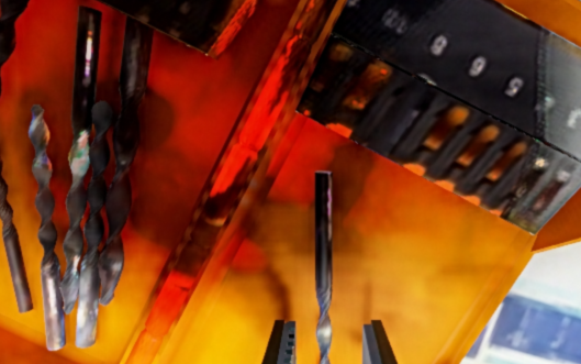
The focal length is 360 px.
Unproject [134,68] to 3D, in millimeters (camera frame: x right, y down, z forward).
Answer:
(-50, -36, 122)

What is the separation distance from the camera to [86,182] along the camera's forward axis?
13.8 cm

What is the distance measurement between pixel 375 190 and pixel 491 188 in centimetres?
3.8

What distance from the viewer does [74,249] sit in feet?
0.455

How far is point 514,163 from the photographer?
110 millimetres

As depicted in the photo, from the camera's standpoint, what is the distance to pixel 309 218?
13.4 centimetres

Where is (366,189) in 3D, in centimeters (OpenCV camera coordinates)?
(2.8, 0.3, 13.0)

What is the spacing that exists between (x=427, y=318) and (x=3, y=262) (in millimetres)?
162

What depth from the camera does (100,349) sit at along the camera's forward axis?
0.150 meters

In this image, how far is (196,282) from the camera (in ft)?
0.387

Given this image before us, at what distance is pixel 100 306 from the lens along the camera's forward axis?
147mm

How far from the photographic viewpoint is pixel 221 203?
0.111 m

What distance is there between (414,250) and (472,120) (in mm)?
52

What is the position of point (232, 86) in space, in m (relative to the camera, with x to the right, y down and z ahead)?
(-0.020, -0.033, 0.128)

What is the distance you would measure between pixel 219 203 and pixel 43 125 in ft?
0.238

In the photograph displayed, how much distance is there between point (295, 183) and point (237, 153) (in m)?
0.031

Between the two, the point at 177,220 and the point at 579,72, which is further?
the point at 177,220

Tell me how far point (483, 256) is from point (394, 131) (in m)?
0.061

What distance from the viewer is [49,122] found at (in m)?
0.136

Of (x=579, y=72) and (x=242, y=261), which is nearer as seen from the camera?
(x=579, y=72)
